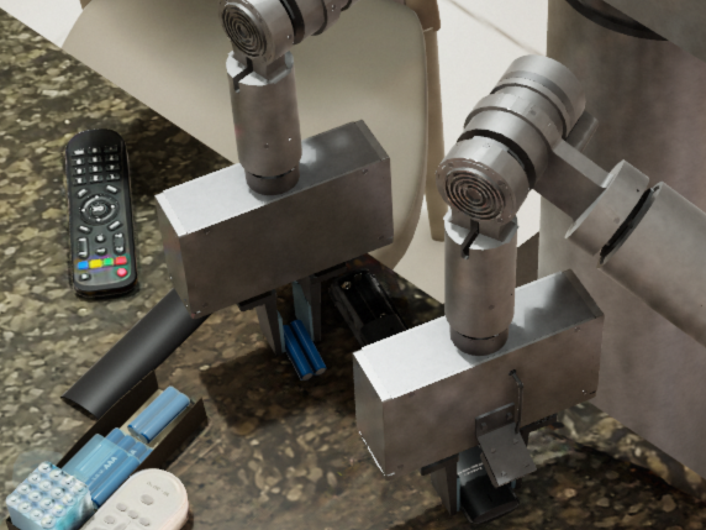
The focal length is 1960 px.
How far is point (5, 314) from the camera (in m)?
1.445
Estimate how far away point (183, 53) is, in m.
2.106
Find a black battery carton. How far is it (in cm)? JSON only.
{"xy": [162, 445], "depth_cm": 133.6}
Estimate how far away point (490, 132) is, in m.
1.093
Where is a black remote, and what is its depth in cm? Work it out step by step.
Location: (104, 225)
Edge pixels: (69, 214), (133, 210)
Size in the image = √((133 - 69)² + (214 - 210)²) = 64 px
True size ≈ 4.9 cm
Distance = focal length × true size / size in the image = 1960 × 4.9 / 64 = 150.1 cm
